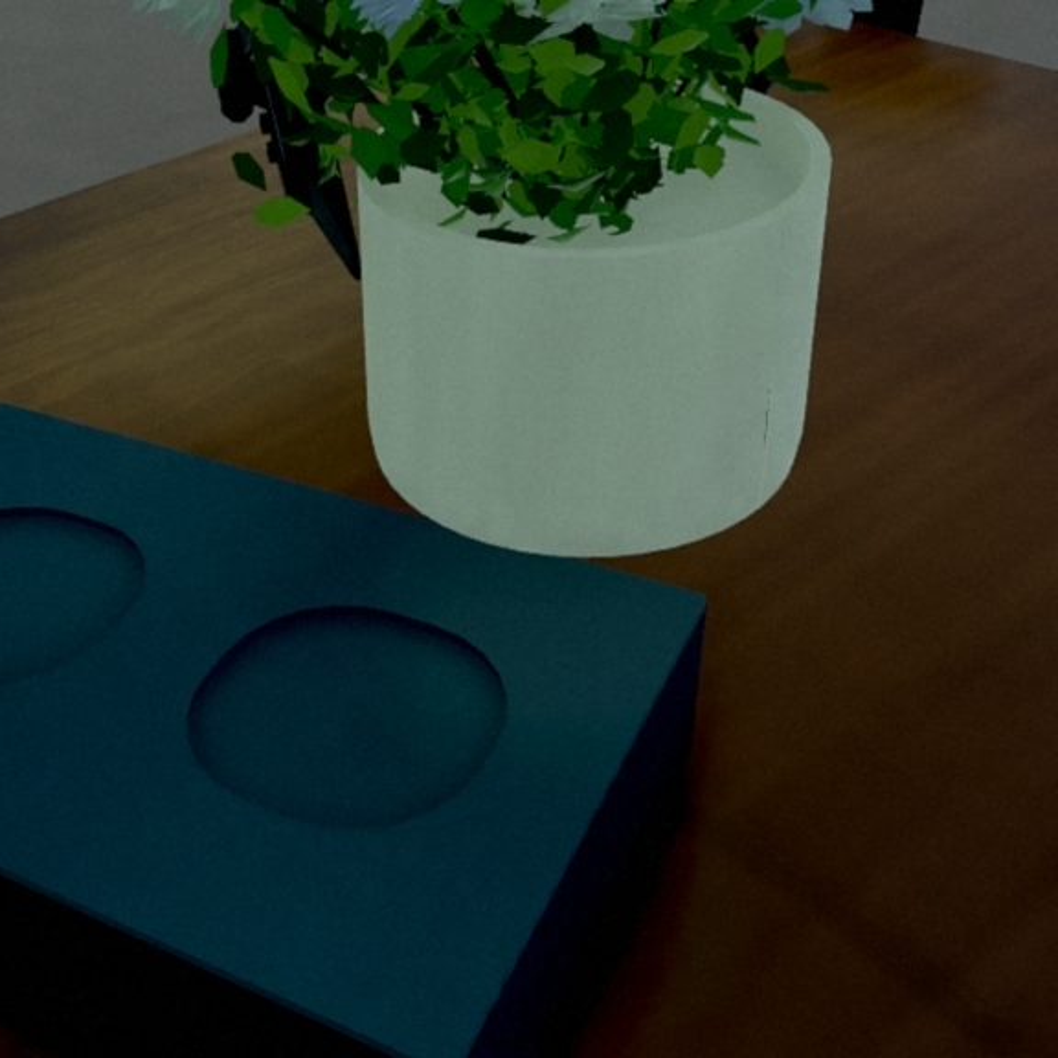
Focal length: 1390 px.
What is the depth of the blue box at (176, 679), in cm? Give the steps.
Physical size ~ 16.2 cm
Endpoints: (80, 1035), (235, 466)
Apparent size = sqrt((235 - 80)**2 + (1035 - 466)**2) = 590 px
Distance = focal length * physical size / apparent size = 1390 * 16.2 / 590 = 38.2 cm
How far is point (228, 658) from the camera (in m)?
0.351
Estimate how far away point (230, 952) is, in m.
0.278
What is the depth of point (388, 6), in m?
0.254
